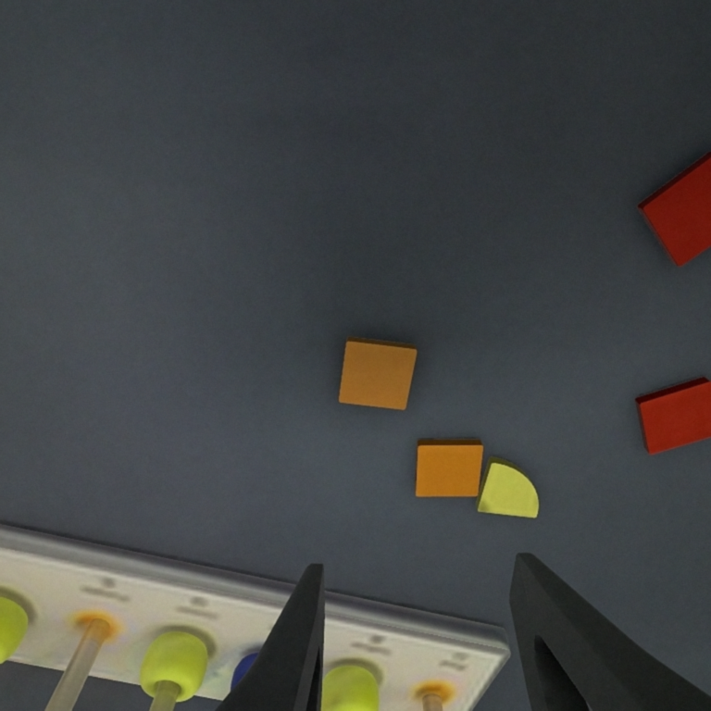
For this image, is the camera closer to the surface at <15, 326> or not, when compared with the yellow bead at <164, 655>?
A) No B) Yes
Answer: B
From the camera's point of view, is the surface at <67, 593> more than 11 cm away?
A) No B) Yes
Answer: B
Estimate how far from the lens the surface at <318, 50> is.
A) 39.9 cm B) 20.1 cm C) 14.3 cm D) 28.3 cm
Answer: C
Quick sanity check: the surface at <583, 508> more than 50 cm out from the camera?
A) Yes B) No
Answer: B
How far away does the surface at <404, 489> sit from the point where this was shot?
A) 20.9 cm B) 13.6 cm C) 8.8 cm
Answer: A
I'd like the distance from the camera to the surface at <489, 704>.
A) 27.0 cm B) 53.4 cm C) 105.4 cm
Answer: A
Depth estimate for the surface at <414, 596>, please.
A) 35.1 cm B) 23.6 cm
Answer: B
